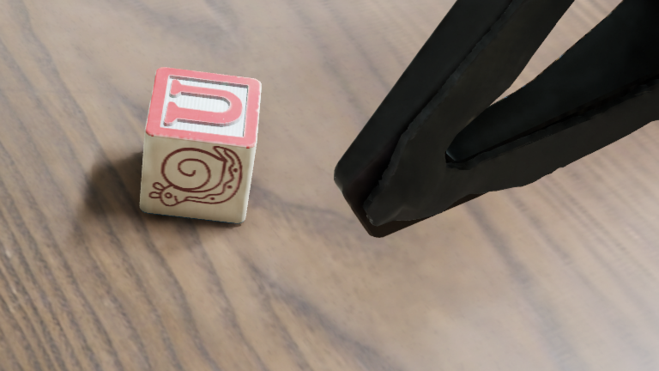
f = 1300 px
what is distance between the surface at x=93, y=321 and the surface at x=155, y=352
1.9 centimeters
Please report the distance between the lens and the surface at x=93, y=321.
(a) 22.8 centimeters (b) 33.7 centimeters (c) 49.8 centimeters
(b) 33.7 centimeters
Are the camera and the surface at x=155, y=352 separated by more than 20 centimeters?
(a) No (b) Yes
(b) Yes
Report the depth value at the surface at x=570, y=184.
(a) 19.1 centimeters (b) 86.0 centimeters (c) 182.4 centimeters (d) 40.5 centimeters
(d) 40.5 centimeters
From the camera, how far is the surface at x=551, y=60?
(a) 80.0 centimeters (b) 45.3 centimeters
(b) 45.3 centimeters
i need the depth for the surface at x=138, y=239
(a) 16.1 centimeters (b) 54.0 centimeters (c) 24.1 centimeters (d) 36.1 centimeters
(d) 36.1 centimeters
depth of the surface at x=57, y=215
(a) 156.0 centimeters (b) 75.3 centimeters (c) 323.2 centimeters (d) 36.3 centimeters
(d) 36.3 centimeters
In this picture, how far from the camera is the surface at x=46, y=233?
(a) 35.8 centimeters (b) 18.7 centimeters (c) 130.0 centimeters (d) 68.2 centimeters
(a) 35.8 centimeters
